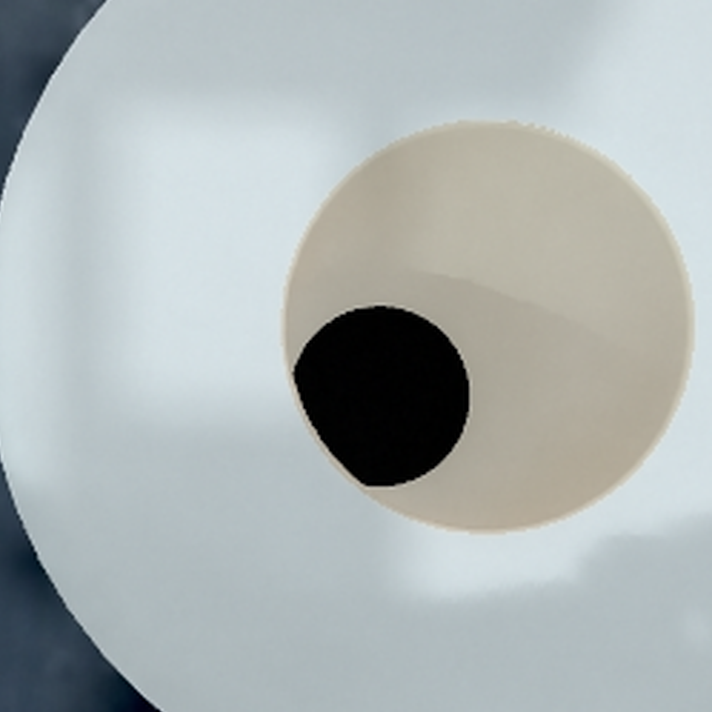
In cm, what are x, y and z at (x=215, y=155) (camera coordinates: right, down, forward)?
(-1.3, -1.9, 11.7)

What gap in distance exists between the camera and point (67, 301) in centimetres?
11.6

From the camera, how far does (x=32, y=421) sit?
0.115 meters

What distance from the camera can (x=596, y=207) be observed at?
0.127 metres

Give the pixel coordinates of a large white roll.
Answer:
[564,621]

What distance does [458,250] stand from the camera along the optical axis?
7.06 inches

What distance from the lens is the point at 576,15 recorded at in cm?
11.7

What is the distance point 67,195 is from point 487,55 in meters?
0.043

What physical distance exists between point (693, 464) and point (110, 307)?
5.8 centimetres

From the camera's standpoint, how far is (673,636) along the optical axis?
111 mm

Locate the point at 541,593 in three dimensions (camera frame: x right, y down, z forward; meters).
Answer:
(0.018, 0.023, 0.112)

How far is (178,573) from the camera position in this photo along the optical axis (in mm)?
113

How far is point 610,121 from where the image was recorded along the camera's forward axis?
0.116 m

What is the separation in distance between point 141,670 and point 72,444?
23 millimetres
